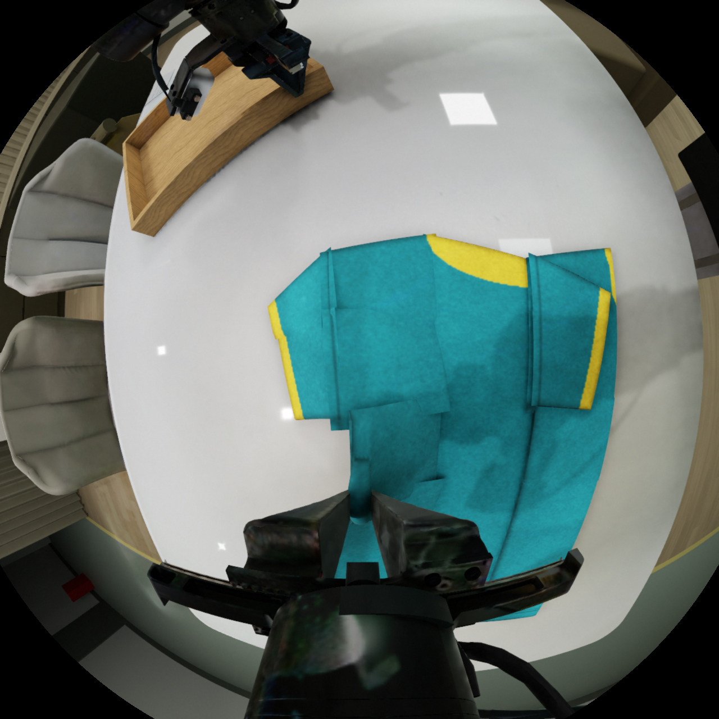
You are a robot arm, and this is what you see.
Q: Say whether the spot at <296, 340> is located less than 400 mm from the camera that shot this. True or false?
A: True
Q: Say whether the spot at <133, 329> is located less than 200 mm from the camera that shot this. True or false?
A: False
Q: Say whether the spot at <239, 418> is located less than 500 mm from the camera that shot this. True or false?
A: True
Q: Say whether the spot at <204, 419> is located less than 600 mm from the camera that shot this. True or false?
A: True
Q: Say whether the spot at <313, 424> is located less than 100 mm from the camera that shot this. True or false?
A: False
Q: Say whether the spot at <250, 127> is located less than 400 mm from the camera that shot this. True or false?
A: True
